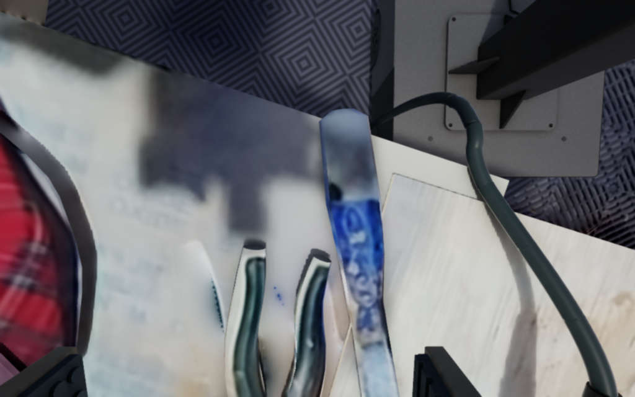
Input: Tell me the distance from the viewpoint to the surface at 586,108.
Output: around 644 millimetres
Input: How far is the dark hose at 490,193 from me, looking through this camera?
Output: around 182 millimetres
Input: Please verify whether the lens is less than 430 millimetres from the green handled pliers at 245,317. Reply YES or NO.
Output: YES
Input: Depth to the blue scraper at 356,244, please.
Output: around 183 millimetres
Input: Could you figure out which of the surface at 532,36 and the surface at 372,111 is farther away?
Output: the surface at 372,111
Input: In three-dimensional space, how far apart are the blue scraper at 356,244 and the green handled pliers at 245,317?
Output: around 90 millimetres
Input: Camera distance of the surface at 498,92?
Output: around 573 millimetres
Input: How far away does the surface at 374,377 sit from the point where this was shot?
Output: around 190 millimetres
